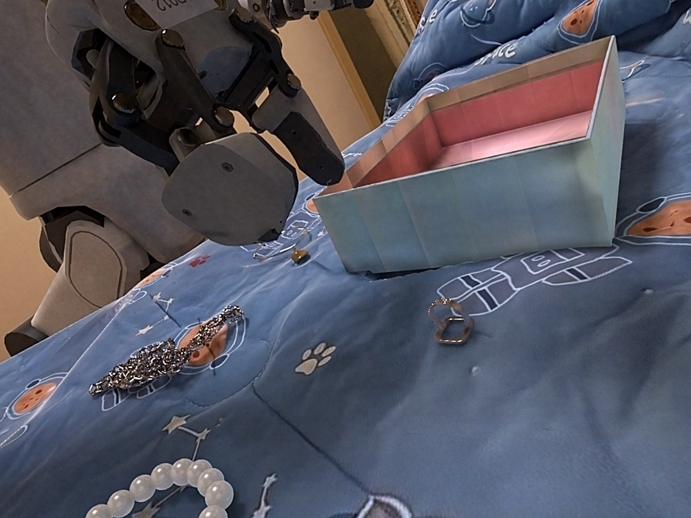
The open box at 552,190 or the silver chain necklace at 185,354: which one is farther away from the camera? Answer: The silver chain necklace
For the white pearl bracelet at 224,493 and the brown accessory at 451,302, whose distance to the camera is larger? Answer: The brown accessory
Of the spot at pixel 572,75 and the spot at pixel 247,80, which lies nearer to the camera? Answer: The spot at pixel 247,80
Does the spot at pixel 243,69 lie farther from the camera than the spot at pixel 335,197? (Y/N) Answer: N
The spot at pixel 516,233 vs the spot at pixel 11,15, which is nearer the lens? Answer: The spot at pixel 516,233
